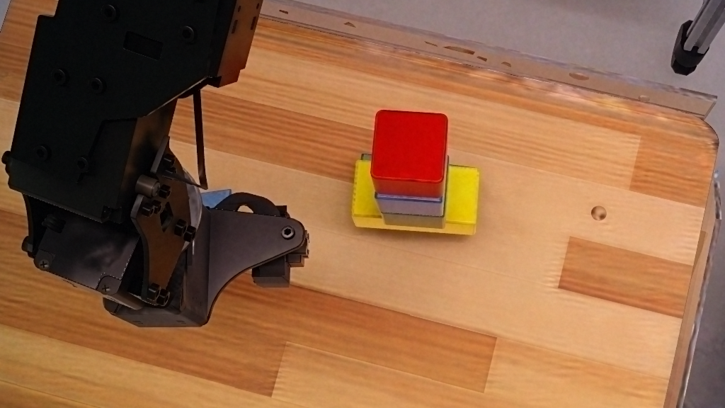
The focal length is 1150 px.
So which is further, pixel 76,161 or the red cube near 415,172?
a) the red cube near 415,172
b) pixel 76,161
a
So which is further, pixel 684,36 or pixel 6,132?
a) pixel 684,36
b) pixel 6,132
a
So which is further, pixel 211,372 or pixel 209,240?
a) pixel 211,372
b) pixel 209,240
a
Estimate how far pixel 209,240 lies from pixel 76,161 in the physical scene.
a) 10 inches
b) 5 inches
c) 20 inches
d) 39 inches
b
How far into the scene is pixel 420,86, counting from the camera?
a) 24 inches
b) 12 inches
a
